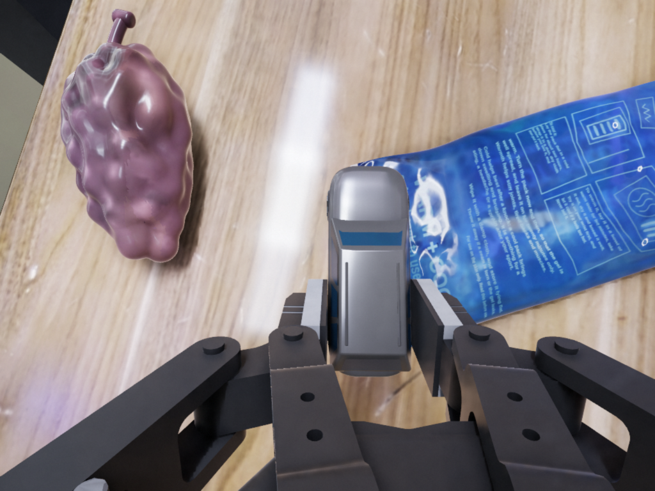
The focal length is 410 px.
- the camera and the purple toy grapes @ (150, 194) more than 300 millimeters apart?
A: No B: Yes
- A
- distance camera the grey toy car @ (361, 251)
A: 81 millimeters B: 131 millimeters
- B
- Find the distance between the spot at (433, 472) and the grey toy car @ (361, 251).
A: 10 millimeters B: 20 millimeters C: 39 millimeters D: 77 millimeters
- D
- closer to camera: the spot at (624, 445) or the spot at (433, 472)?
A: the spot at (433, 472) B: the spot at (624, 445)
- A
